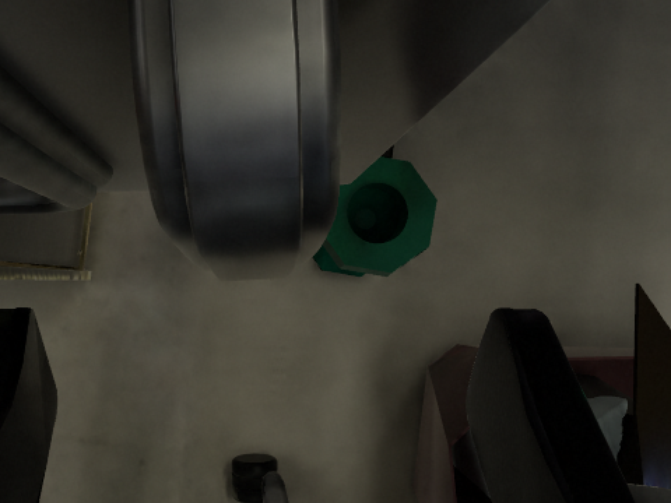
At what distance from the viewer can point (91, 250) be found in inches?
37.52

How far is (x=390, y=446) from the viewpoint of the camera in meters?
0.996

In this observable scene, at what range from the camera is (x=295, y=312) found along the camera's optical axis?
0.987m

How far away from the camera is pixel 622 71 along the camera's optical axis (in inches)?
41.71

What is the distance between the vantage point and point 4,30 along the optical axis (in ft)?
0.266

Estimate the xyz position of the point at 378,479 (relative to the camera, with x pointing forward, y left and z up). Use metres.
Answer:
(0.992, -0.054, -0.307)

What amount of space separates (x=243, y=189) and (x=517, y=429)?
49 mm

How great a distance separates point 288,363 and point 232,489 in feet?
0.584

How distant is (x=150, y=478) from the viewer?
37.47 inches

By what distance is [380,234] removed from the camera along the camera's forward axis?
849 mm

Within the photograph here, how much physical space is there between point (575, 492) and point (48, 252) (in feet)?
2.432

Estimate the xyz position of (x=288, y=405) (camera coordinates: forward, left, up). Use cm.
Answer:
(98.0, 6.6, -20.8)

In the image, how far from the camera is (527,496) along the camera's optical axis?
0.089m

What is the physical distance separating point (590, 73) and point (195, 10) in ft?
3.541

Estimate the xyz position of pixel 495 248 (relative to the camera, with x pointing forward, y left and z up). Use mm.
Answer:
(1026, -213, 5)

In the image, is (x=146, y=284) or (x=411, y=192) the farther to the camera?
(x=146, y=284)

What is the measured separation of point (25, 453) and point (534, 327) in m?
0.067

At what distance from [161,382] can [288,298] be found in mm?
205

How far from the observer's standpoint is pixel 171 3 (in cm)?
5.9
